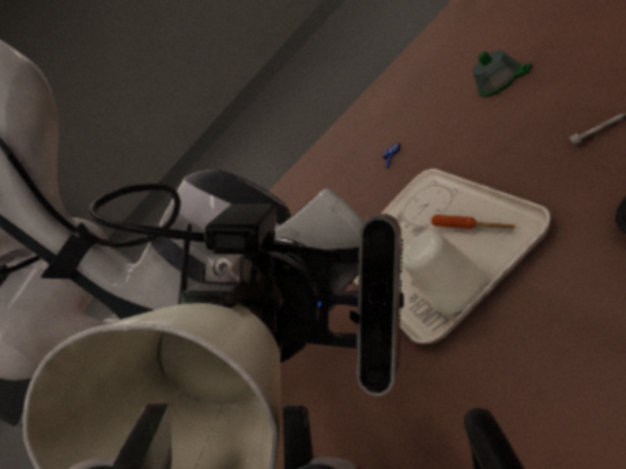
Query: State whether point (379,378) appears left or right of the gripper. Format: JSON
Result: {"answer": "right"}
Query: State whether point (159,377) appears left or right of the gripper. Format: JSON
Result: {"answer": "left"}
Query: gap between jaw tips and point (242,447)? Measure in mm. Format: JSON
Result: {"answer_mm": 44}
